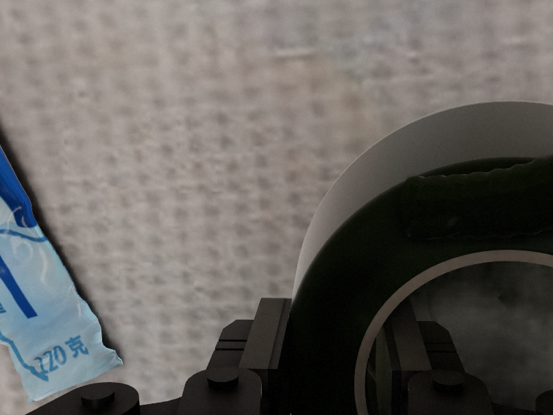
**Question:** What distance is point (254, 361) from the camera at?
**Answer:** 124 millimetres, roughly.

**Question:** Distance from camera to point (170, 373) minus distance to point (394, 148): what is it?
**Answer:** Roughly 141 millimetres farther from the camera.

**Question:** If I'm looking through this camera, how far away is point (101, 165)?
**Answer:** Close to 279 millimetres.

